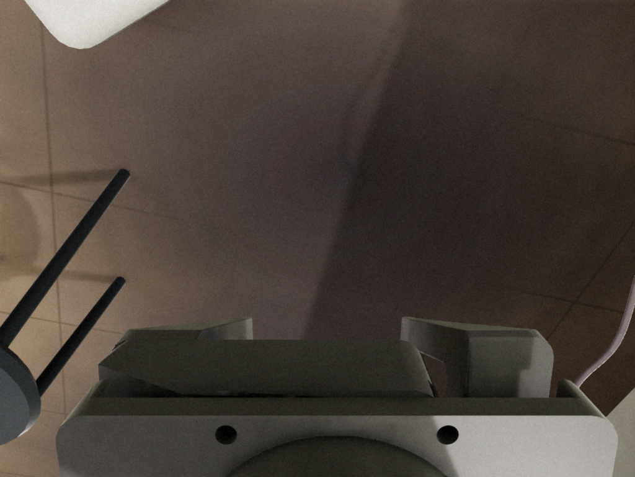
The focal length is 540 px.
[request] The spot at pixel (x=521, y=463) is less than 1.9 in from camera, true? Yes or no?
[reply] No
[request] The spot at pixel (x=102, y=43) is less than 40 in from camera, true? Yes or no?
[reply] Yes
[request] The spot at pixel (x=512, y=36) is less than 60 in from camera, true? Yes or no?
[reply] Yes
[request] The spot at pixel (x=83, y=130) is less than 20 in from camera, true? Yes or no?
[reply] No
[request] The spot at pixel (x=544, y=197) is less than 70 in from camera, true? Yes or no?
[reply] Yes
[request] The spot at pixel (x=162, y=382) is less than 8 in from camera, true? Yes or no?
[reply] Yes
